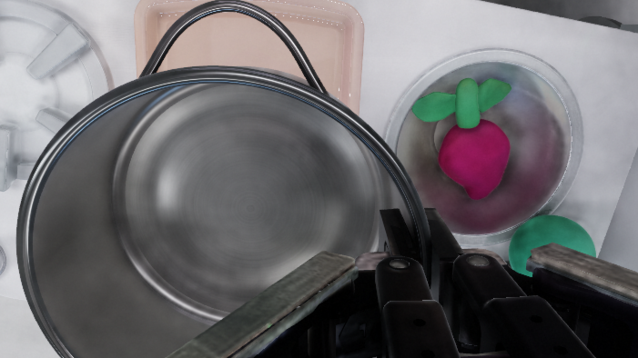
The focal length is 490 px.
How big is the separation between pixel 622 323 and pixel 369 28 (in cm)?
29.0

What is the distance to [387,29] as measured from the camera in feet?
1.196

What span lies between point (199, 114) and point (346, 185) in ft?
0.204

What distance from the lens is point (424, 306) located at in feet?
0.328

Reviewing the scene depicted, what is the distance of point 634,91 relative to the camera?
0.387m

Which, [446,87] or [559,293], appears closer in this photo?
[559,293]

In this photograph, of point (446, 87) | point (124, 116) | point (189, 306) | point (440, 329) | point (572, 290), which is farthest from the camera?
point (446, 87)

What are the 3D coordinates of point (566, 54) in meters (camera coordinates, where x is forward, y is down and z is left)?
(0.376, -0.096, -0.190)

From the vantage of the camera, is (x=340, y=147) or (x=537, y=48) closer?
(x=340, y=147)

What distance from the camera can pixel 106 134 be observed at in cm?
16.7

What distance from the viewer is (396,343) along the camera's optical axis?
90mm

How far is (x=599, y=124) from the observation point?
39.4 centimetres

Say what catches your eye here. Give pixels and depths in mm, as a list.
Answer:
- pink plush toy (471, 160): 412 mm

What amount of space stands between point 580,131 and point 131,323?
0.359 metres

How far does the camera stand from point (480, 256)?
12.7 cm

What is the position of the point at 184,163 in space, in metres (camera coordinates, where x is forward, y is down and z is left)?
(0.192, -0.006, 0.052)

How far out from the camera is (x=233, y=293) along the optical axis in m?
0.211

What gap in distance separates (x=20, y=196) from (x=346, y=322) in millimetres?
366
